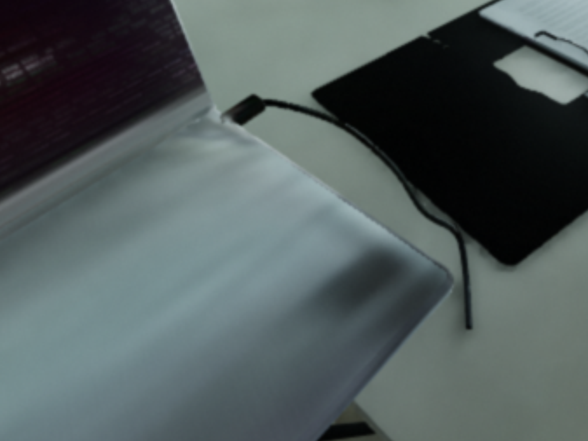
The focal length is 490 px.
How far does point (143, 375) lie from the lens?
10.41 inches

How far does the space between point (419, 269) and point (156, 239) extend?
162mm

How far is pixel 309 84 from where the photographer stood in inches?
24.22

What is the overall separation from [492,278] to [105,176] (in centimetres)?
31.1

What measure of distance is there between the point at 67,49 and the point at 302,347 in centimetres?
22.4

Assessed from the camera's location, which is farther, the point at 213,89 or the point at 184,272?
the point at 213,89

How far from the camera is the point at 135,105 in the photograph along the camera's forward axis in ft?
1.154

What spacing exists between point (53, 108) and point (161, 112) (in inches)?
2.76

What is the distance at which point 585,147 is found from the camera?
461 mm

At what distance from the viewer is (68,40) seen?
1.007 feet

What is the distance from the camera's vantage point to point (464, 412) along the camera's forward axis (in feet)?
1.134

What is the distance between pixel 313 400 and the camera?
24.0cm

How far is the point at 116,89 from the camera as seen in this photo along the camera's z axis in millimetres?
338

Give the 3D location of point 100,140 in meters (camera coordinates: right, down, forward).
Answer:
(-0.128, -0.056, 0.349)

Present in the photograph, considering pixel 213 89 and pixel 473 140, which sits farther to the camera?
pixel 213 89

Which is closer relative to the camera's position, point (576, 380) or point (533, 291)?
point (576, 380)

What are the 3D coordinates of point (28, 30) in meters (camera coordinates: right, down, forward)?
(-0.147, -0.108, 0.292)
